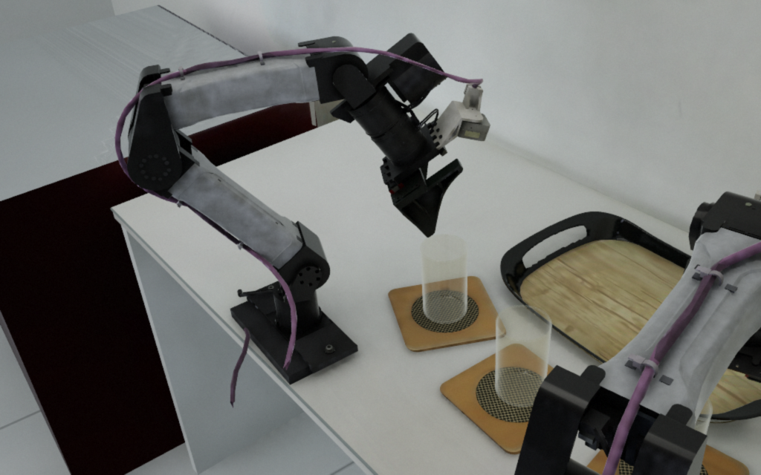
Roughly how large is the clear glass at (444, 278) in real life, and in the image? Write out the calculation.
Actual size ≈ 13.2 cm
Edge pixels: (444, 233), (444, 323)
Size in pixels = 323 − 233 = 90 px
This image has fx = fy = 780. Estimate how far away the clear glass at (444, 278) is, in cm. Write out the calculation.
Depth = focal length × actual size ÷ size in pixels = 780 × 13.2 ÷ 90 = 114.4 cm
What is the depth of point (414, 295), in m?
1.219
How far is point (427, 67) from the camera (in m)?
0.913
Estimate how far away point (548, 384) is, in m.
0.453
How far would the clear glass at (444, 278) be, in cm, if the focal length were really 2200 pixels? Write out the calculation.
Depth = focal length × actual size ÷ size in pixels = 2200 × 13.2 ÷ 90 = 322.7 cm
